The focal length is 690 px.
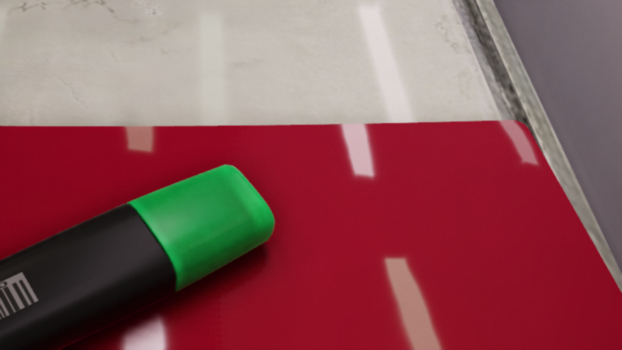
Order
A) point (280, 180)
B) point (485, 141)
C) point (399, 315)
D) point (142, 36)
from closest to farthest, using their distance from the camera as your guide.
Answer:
point (399, 315) → point (280, 180) → point (485, 141) → point (142, 36)

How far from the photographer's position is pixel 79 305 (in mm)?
162

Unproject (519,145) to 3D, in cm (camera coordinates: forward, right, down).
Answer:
(25.3, 7.7, -1.1)

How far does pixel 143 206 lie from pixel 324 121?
94mm

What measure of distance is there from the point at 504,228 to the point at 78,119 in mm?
150

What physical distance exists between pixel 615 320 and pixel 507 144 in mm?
74

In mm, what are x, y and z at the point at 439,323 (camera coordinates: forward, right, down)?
(196, 36, 42)

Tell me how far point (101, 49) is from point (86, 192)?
3.44 inches

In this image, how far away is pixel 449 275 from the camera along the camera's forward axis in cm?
20.8

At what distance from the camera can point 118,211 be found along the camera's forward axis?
0.592 ft

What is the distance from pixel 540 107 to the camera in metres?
0.332

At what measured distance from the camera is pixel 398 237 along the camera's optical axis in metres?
0.214

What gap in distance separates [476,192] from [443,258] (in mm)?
33

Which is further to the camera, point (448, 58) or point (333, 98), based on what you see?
point (448, 58)

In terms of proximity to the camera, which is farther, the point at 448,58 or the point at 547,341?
the point at 448,58

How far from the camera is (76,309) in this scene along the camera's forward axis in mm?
162

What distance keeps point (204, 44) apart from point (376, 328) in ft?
0.470

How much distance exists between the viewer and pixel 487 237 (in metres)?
0.220

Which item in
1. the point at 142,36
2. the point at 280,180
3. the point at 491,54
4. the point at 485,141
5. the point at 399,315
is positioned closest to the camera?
the point at 399,315

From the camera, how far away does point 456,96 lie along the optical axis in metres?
0.277

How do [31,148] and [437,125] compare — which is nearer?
[31,148]

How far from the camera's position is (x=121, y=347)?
173 mm

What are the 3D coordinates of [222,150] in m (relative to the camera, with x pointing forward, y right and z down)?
(0.224, -0.029, -0.008)
